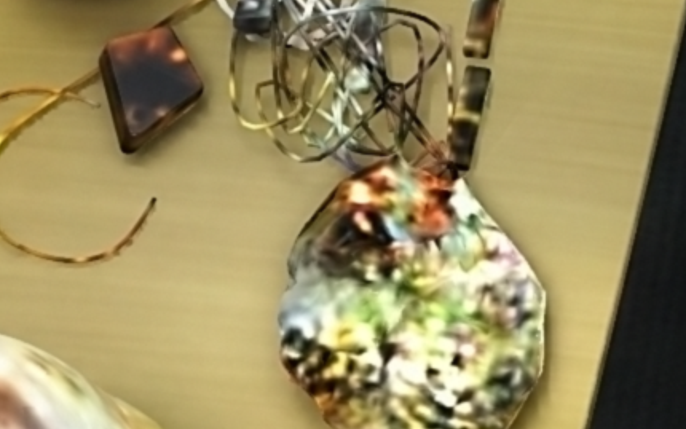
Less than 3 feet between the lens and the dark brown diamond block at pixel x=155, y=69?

No

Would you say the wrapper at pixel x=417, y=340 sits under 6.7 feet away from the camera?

Yes

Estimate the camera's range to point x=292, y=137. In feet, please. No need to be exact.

5 feet

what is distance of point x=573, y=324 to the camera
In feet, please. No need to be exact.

5 feet

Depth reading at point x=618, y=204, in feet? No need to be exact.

5 feet

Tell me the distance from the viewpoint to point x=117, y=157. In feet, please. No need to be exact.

5 feet

